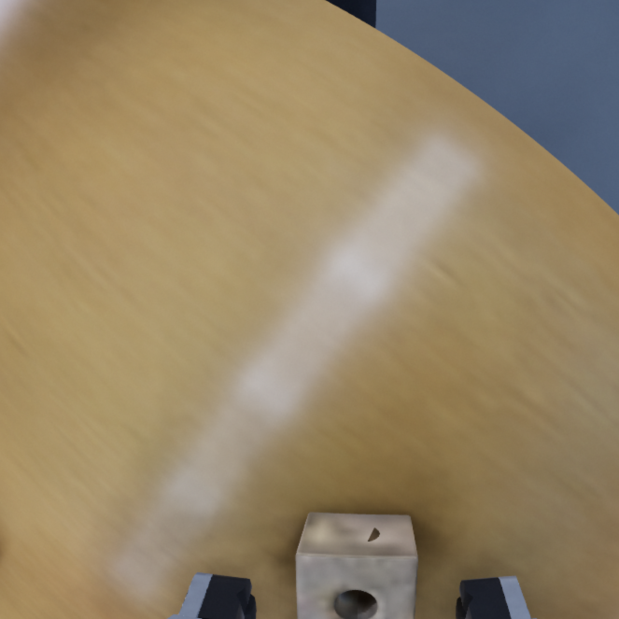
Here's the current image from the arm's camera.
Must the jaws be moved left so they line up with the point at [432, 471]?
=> no
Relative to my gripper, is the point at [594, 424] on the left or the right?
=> right
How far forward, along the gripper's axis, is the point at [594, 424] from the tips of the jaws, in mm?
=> 24 millimetres
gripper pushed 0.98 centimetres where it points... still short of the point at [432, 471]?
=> yes
